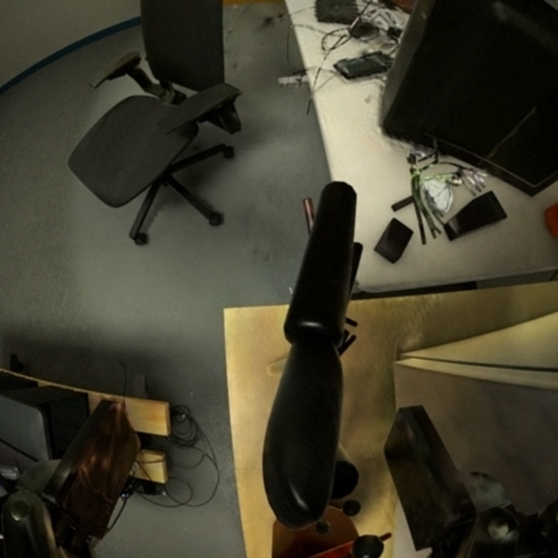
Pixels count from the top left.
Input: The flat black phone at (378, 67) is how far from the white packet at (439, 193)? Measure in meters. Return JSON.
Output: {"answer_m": 0.396}
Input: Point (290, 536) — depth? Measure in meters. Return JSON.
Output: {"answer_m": 0.171}
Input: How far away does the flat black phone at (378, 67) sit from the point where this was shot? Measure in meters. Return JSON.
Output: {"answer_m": 0.567}
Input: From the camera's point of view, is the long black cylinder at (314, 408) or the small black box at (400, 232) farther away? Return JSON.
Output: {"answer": "small black box"}
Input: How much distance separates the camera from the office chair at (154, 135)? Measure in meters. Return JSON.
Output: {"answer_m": 0.859}
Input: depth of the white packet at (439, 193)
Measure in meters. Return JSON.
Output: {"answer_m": 0.489}
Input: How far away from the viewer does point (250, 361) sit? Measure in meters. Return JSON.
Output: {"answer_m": 0.269}
